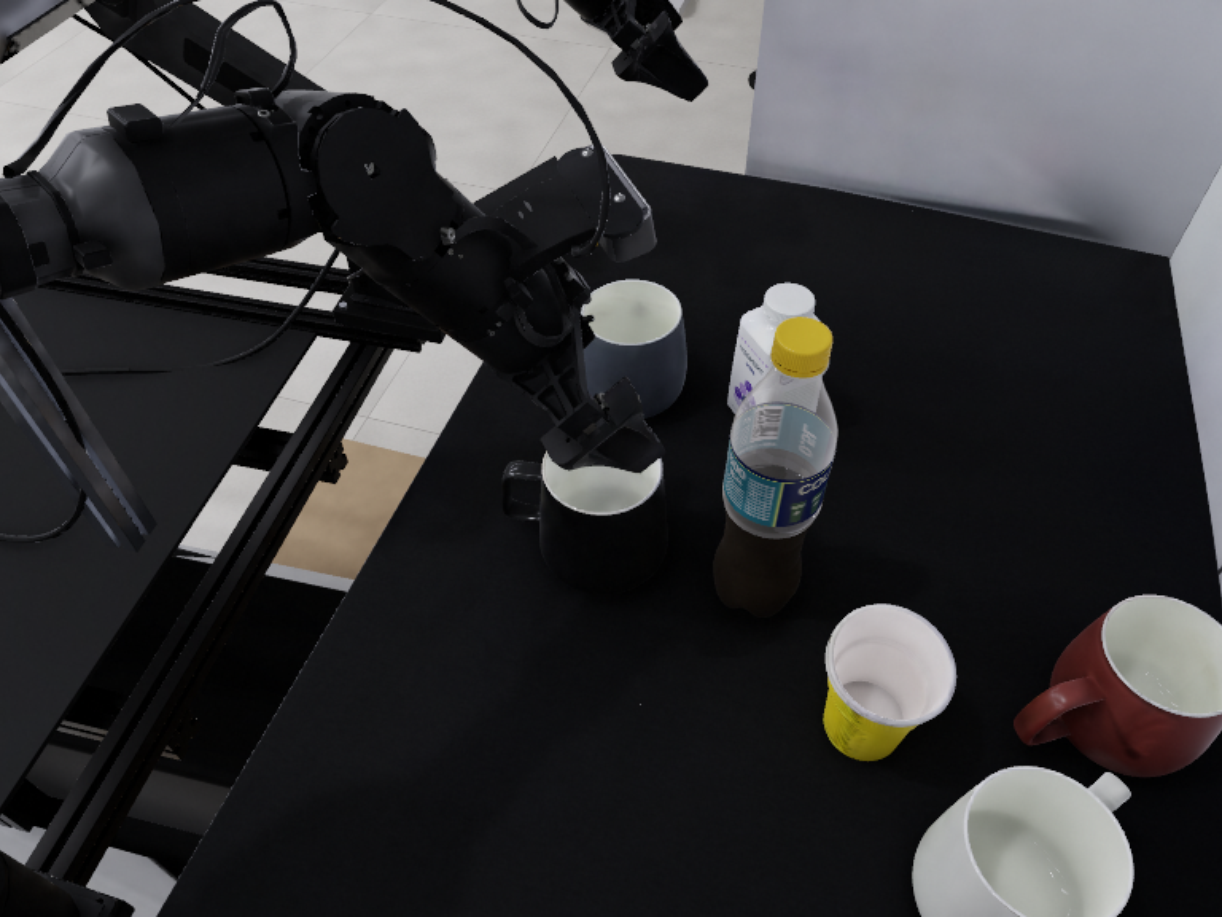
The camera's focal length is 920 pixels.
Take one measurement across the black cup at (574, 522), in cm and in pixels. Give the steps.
Real span ≈ 11.5 cm
Edges: (512, 518), (668, 529)
Apparent span = √((668 − 512)² + (529 − 518)²) = 156 px
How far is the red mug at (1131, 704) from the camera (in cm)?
55.9
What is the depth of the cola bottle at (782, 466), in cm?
54.8
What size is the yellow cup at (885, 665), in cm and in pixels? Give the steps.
Real span ≈ 7.2 cm
Edges: (829, 665), (956, 665)
Apparent span = 956 − 829 = 127 px
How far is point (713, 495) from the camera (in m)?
0.722
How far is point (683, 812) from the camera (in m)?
0.562
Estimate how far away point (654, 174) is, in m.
1.015
